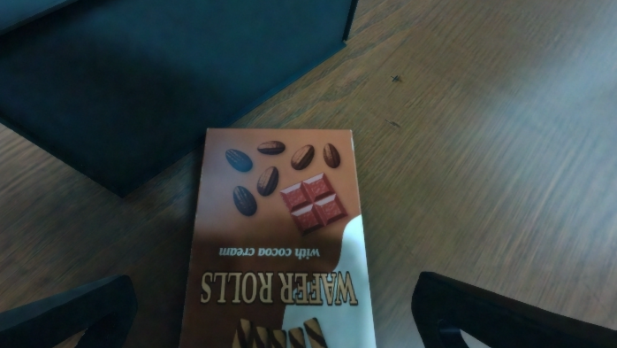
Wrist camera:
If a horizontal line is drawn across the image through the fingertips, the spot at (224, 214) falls above it.
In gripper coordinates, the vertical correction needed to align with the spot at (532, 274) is 2.3 cm down.
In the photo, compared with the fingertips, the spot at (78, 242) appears higher.
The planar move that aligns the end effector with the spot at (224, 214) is 2.3 cm to the left and 1.1 cm up.
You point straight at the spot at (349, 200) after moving 3.4 cm to the right and 1.6 cm up.
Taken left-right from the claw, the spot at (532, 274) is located 13.0 cm to the right.
